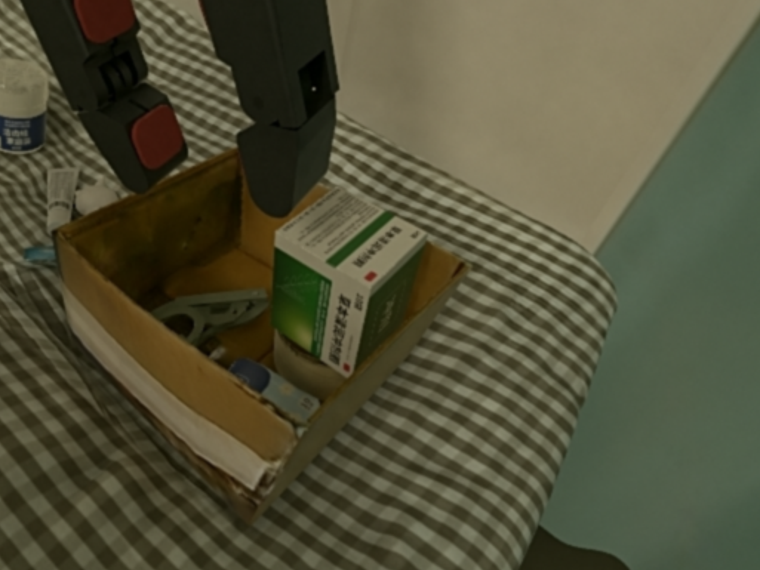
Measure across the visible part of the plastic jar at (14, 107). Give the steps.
Real size ≈ 9.8 cm
Edge pixels: (14, 59), (14, 153)
Size in the image = 153 - 59 = 94 px
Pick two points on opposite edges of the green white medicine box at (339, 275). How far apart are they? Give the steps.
Real size ≈ 10.9 cm
Edge pixels: (302, 347), (376, 205)
Size in the image = √((376 - 302)² + (347 - 205)²) = 160 px
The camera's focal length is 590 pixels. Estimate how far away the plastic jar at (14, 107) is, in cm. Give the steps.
Depth = focal length · real size / size in the image = 590 · 9.8 / 94 = 61.5 cm
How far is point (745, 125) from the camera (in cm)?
46.2
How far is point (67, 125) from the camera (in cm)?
68.9
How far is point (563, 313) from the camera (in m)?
0.51
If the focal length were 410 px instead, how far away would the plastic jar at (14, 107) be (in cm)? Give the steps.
Depth = focal length · real size / size in the image = 410 · 9.8 / 94 = 42.7 cm
